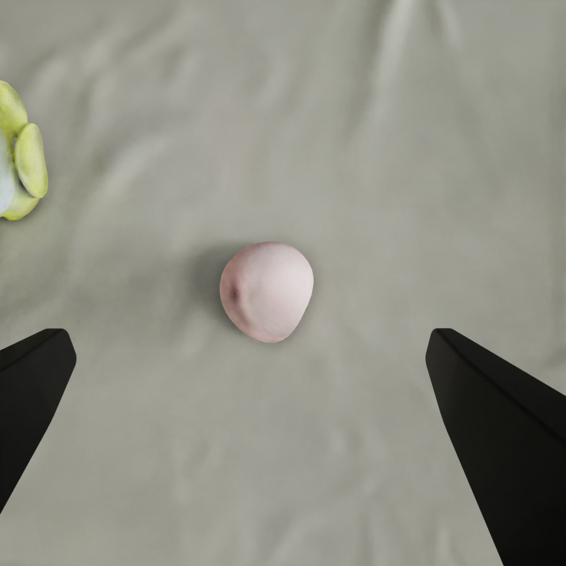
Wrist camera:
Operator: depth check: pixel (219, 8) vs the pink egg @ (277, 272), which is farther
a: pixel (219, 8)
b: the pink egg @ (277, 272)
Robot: a
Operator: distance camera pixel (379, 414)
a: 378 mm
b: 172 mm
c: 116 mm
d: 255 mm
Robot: d
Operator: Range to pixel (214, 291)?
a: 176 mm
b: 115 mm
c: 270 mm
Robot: c
